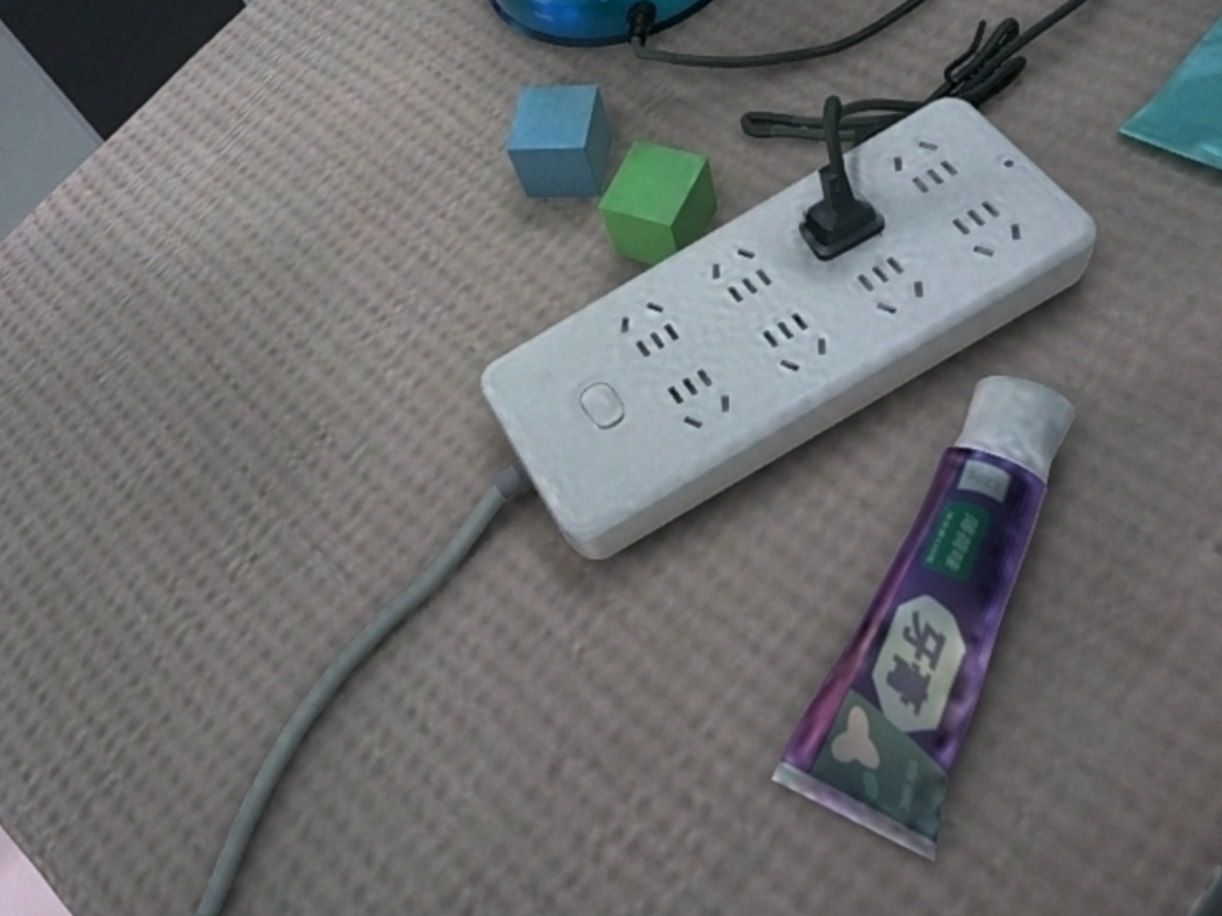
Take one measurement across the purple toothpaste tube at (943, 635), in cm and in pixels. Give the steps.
Actual size ≈ 12.9 cm
Endpoints: (852, 819), (1027, 468)
Size in pixels = sqrt((1027 - 852)^2 + (819 - 468)^2) = 392 px
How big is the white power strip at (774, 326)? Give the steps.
Actual size ≈ 23.8 cm
Endpoints: (498, 489), (1041, 170)
Size in pixels = sqrt((1041 - 498)^2 + (489 - 170)^2) = 630 px
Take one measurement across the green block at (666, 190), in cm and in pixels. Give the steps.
Actual size ≈ 5.1 cm
Endpoints: (630, 258), (687, 152)
Size in pixels = sqrt((687 - 630)^2 + (258 - 152)^2) = 120 px
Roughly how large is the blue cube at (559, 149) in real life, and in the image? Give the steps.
Actual size ≈ 4.9 cm
Endpoints: (559, 86), (559, 197)
Size in pixels = 197 - 86 = 111 px
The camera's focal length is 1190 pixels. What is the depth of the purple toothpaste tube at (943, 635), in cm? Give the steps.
Depth = focal length * actual size / size in pixels = 1190 * 12.9 / 392 = 39.2 cm
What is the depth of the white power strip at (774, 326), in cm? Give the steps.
Depth = focal length * actual size / size in pixels = 1190 * 23.8 / 630 = 45.0 cm
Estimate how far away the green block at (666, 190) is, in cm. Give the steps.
Depth = focal length * actual size / size in pixels = 1190 * 5.1 / 120 = 50.6 cm
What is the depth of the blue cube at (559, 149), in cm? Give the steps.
Depth = focal length * actual size / size in pixels = 1190 * 4.9 / 111 = 52.5 cm
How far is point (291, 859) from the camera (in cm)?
43.6
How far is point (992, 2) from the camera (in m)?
0.525
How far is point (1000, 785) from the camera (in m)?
0.382
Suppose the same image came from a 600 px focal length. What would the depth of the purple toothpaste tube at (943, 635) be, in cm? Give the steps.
Depth = focal length * actual size / size in pixels = 600 * 12.9 / 392 = 19.7 cm
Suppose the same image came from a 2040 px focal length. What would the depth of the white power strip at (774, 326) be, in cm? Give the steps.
Depth = focal length * actual size / size in pixels = 2040 * 23.8 / 630 = 77.1 cm
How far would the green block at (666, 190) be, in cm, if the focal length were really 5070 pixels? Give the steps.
Depth = focal length * actual size / size in pixels = 5070 * 5.1 / 120 = 215.5 cm
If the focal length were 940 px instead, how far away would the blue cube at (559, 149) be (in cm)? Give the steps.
Depth = focal length * actual size / size in pixels = 940 * 4.9 / 111 = 41.5 cm
